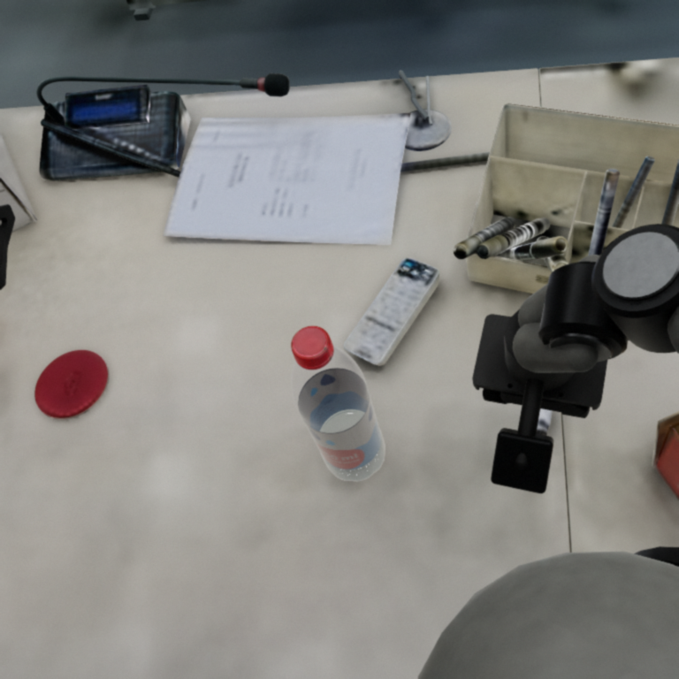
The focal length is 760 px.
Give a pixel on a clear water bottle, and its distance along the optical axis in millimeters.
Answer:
(350, 415), 642 millimeters

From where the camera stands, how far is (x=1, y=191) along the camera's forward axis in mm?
984

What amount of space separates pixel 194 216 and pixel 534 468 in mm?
583

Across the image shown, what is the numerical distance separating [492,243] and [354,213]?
8.36 inches

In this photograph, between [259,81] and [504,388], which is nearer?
[504,388]

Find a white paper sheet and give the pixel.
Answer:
(334, 190)

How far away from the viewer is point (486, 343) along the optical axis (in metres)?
0.634

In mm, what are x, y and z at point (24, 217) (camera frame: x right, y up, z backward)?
(-429, 165, -1031)

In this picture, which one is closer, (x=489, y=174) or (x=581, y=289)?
(x=581, y=289)

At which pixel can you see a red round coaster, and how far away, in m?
(61, 379), 0.893 m

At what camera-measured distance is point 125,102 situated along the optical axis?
105.1 centimetres

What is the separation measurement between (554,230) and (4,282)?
1.930 feet

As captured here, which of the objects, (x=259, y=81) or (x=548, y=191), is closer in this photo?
(x=548, y=191)

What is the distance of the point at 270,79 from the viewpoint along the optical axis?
3.169 ft

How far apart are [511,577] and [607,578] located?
0.83 inches

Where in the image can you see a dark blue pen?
(603, 211)

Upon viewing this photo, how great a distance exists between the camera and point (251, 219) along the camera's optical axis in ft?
3.157

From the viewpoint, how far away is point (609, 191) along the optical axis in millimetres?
743

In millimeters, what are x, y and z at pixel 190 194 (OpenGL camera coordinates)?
(-195, 191, -993)

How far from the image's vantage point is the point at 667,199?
30.83 inches

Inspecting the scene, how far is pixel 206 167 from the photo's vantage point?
39.81 inches
